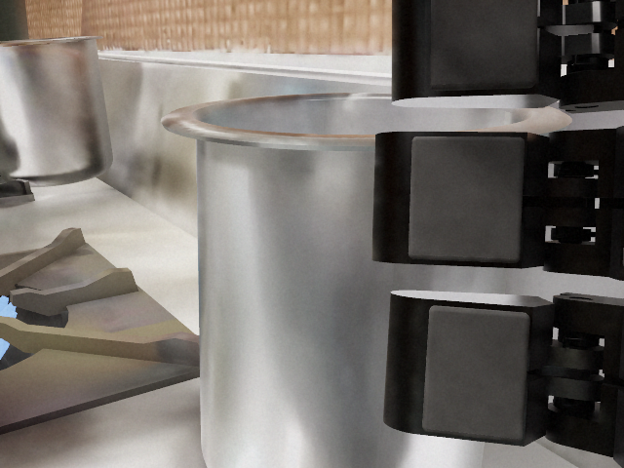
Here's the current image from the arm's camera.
- How much more distant than the burner grate at (124, 320) is the surface at (13, 72) (centimetres)? Digits only.
= 38.3
- Which is at a greater distance from the camera, the surface at (377, 362) or the surface at (422, 424)?
= surface at (377, 362)
- Tell me the distance between the surface at (13, 72) and the burner grate at (124, 320). Use centimetres. Digits only.
= 56.9
- Judging from the image, how far is the surface at (392, 305) from the surface at (377, 362) (centimetres)? Digits only.
= 15.7
- Has the surface at (392, 305) got more than 9 centimeters of space between it and the camera? Return a boolean.
= true
- Checking: how far is the surface at (66, 146) from my camera right now (centimetres)? Digits only.
= 100.4
